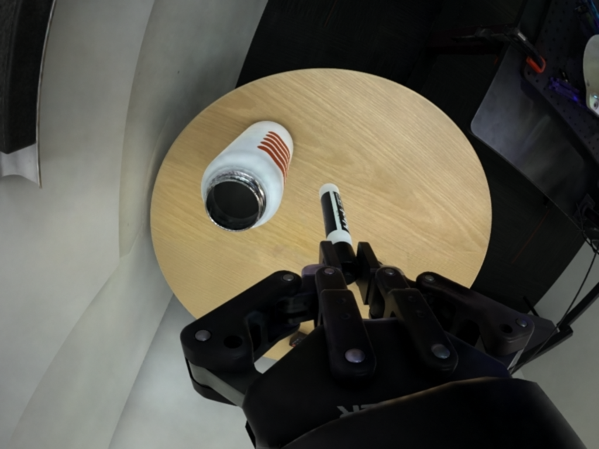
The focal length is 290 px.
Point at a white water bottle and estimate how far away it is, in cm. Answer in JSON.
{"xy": [237, 199], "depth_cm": 37.0}
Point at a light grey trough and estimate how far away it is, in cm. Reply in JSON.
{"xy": [21, 160], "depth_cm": 14.5}
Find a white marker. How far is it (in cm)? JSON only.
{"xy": [330, 191], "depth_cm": 24.2}
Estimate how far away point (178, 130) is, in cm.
61.8
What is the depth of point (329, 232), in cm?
19.1
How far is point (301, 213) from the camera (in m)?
0.532
